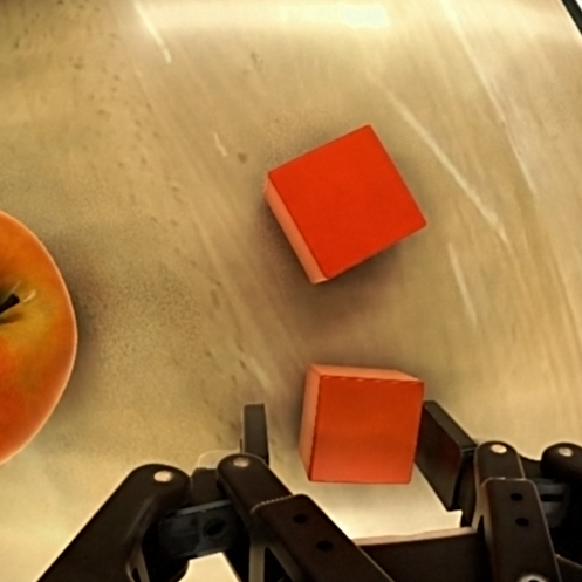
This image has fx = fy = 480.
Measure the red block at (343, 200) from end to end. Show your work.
Actual size ~ 4.1 cm
Opposite edges: (285, 232), (398, 171)
Size in pixels = sqrt((398 - 285)**2 + (232 - 171)**2) = 128 px
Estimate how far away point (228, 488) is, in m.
0.102
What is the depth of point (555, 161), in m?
0.166
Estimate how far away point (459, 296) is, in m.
0.165
